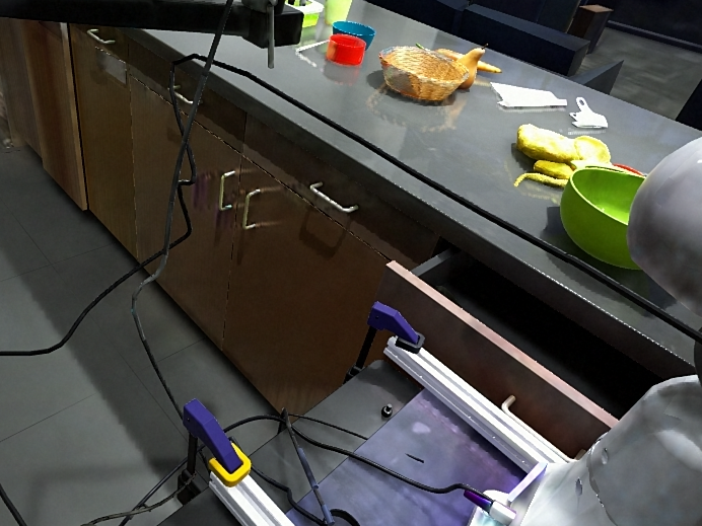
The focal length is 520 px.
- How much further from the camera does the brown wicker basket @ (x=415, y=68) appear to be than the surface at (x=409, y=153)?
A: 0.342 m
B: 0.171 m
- A
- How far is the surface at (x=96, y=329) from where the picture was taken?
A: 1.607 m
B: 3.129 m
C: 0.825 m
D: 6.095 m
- A
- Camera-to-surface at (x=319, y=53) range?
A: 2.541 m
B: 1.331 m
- B
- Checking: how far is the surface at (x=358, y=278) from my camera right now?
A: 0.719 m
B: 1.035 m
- B
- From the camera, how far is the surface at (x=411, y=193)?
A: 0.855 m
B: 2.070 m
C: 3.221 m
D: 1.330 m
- A
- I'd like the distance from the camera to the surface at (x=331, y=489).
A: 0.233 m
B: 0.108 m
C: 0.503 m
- C
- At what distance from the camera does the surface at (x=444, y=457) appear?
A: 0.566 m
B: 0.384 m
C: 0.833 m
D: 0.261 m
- A
